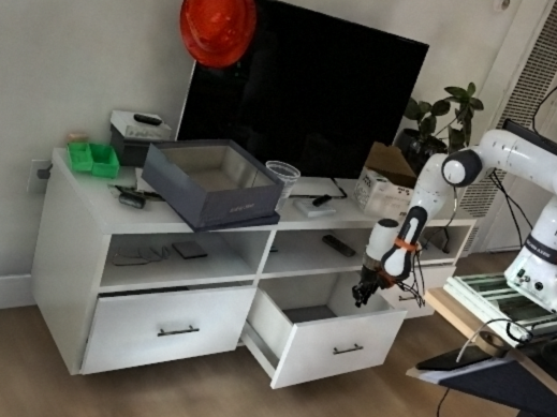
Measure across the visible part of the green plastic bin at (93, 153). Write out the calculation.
Actual span: about 14.1 cm
Edge pixels: (69, 156), (118, 163)
Span in the image = sqrt((118 - 69)^2 + (163 - 156)^2) = 49 px
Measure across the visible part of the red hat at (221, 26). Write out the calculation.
Actual span: about 22.3 cm
Edge pixels: (180, 26), (255, 26)
Span in the image = 255 - 180 = 75 px
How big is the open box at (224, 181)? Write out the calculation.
Actual span: about 38.3 cm
Edge pixels: (150, 185), (281, 179)
Span in the image = sqrt((281 - 150)^2 + (185 - 179)^2) = 131 px
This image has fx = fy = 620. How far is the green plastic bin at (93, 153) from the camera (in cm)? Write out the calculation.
Depth = focal length * actual span / span in the image = 620 * 14.1 / 49 = 178.4 cm
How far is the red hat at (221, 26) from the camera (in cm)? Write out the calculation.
Depth = focal length * actual span / span in the image = 620 * 22.3 / 75 = 184.3 cm
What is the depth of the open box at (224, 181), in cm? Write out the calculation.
Depth = focal length * actual span / span in the image = 620 * 38.3 / 131 = 181.3 cm
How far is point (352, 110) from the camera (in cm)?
230.5
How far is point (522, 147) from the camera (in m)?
1.71
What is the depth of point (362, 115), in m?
2.35
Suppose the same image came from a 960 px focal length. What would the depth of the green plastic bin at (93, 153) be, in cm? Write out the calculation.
Depth = focal length * actual span / span in the image = 960 * 14.1 / 49 = 276.2 cm
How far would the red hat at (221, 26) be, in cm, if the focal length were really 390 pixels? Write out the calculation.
Depth = focal length * actual span / span in the image = 390 * 22.3 / 75 = 116.0 cm
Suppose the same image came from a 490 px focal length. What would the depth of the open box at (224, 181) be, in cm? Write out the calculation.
Depth = focal length * actual span / span in the image = 490 * 38.3 / 131 = 143.3 cm
